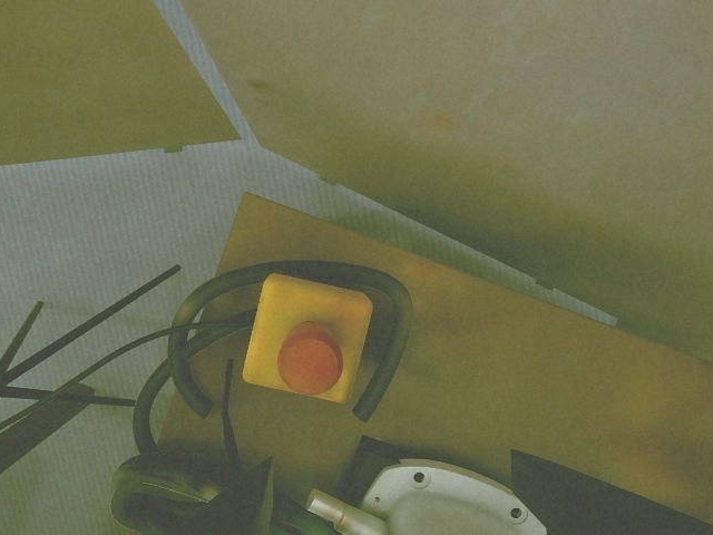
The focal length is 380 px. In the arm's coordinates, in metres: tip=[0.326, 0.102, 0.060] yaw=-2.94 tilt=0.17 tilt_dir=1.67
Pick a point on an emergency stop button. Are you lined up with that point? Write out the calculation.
Emergency stop button: at (289, 327)
Going straight down, the gripper lands at: (350, 360)
Gap right in the image ≈ -0.039 m
Gap up in the image ≈ 0.022 m
Image right, in the arm's axes = (cos(yaw), sin(yaw)) = (cos(-2.94), sin(-2.94)) = (-0.980, -0.200)
Image up, in the arm's axes = (-sin(yaw), cos(yaw)) = (0.200, -0.980)
Move = gap right × image right + gap up × image up = -0.039 × (-0.980, -0.200) + 0.022 × (0.200, -0.980) = (0.043, -0.014) m
Goal = tip + move = (0.326, 0.102) + (0.043, -0.014) = (0.369, 0.088) m
Distance to move = √(0.043² + (-0.014)²) = 0.045 m
Lined up (within 0.02 m)? 0.045 ≥ 0.02, so no
